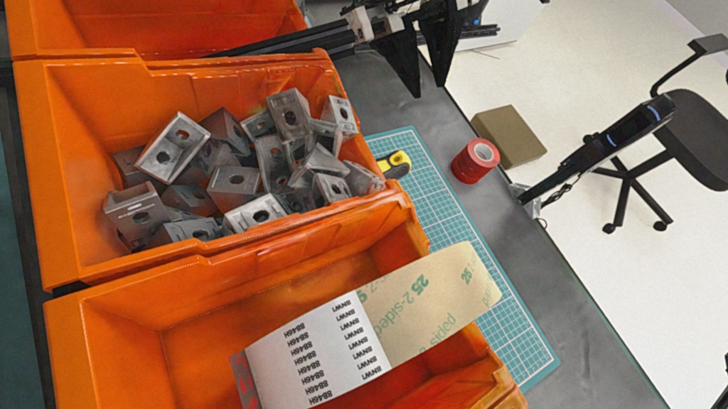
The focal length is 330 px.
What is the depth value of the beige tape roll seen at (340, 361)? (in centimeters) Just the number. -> 9.8
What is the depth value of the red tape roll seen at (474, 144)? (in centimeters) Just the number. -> 55.4
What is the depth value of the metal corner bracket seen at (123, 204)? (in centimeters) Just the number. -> 13.6
